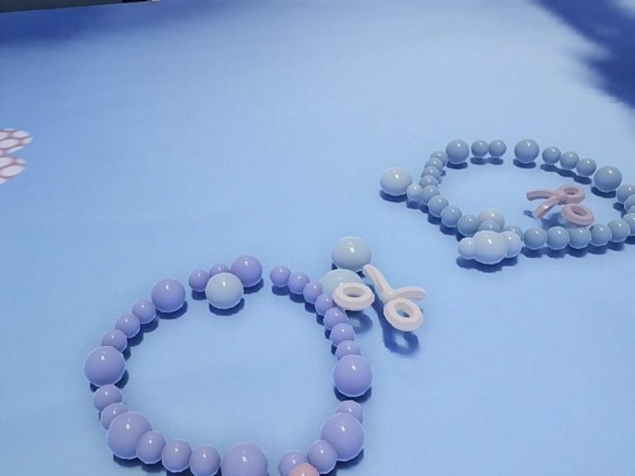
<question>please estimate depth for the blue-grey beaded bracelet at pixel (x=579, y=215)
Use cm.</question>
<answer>15 cm</answer>
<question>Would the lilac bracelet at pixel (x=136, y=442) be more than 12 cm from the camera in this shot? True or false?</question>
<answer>false</answer>
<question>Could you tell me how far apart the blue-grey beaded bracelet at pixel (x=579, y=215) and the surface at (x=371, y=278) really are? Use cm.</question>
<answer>6 cm</answer>
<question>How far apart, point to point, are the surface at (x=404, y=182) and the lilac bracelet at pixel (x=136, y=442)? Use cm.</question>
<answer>10 cm</answer>
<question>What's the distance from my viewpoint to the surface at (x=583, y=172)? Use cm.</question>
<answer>17 cm</answer>
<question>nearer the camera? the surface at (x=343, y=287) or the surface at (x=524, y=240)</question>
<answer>the surface at (x=343, y=287)</answer>
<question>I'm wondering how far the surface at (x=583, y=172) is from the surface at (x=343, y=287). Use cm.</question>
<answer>10 cm</answer>
